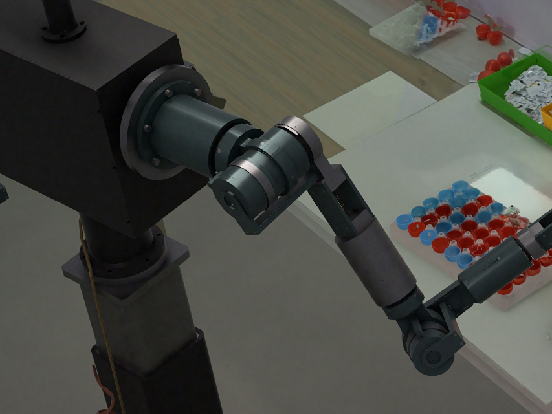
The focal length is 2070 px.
- Would you say the plastic capsule holder at [530, 286] is behind the white sheet at [393, 94], depth-wise, from the camera's view? (yes/no)
- No
- Q: distance between the plastic capsule holder at [530, 286] and the white sheet at [393, 94], in metres? Reply in plain English.
- approx 0.66 meters
- If you measured from the camera, would the surface at [112, 145] or the surface at [336, 102] be closer? Reply in plain English.
- Looks like the surface at [112, 145].
- Which of these two is further from the camera: the surface at [184, 350], the surface at [214, 189]? Reply in plain English.
- Probably the surface at [184, 350].
- For this image, determine the depth of the surface at [264, 162]. Measure in metres. Reply in plain English.
- I'd estimate 2.76 meters.
- is the surface at [333, 173] closer than 5 meters to the camera
(yes/no)
- Yes
- How far would I have to move to get from the surface at [214, 189] to the surface at [336, 102] in a straight line, in metres? Reply in plain English.
- Around 1.18 meters.
